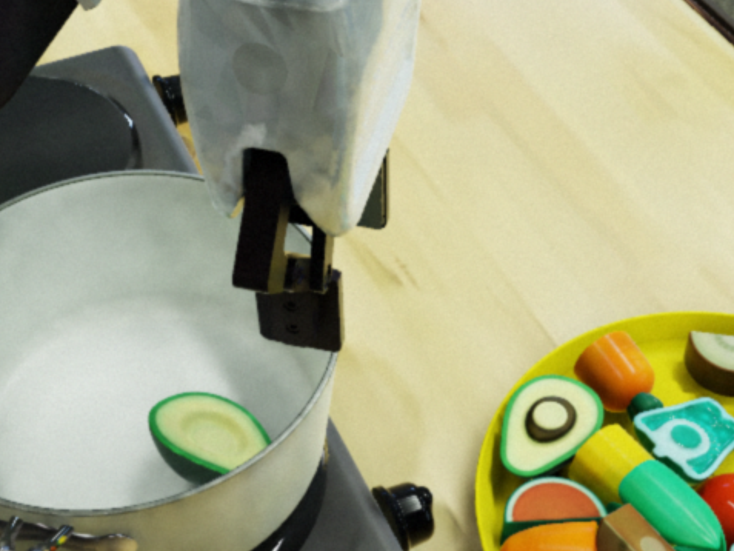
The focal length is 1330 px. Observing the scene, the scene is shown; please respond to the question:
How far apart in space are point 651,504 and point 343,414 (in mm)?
176

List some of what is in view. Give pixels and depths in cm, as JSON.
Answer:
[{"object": "half-round toy food", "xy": [711, 370], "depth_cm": 70.3}]

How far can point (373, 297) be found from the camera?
2.535 feet

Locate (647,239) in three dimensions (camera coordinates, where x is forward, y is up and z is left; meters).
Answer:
(0.801, 0.022, -0.170)

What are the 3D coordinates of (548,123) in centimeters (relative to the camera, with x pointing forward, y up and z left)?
(87.5, 10.0, -12.0)

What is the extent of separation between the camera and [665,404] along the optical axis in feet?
2.332

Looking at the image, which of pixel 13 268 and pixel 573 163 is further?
pixel 573 163

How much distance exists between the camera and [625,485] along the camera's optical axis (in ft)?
2.083

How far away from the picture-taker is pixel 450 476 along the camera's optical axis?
68.7 centimetres

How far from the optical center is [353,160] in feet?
1.365

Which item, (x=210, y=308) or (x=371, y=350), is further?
(x=371, y=350)

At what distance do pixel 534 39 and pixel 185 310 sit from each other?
39.3cm

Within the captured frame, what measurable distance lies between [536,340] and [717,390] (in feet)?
0.342

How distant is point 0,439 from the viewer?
61.1 centimetres

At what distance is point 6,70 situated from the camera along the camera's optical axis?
1.283 ft

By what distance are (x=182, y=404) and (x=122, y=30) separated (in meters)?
0.433

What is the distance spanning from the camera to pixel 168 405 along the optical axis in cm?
58.8

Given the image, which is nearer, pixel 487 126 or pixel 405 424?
pixel 405 424
